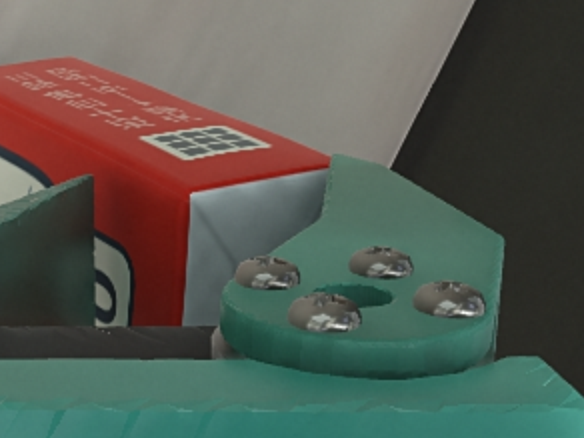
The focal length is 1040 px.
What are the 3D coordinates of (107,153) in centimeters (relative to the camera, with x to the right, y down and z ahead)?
(-2.4, -0.9, 13.6)

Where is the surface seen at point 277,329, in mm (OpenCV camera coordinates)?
(-1, 7, 71)

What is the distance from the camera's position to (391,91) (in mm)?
288

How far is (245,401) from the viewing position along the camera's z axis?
0.208 feet

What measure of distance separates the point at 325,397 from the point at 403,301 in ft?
0.050

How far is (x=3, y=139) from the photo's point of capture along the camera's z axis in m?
0.158

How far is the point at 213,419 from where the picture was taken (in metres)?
0.062

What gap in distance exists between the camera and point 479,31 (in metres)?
0.295

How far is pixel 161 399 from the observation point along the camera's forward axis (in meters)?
0.063

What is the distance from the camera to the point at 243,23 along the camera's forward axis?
0.248 meters

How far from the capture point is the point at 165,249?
0.415 feet

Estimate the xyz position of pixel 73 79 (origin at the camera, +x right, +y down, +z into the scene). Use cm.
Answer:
(-3.6, -2.3, 17.1)

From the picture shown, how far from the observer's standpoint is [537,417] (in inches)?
2.56

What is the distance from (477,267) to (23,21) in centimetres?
14.8
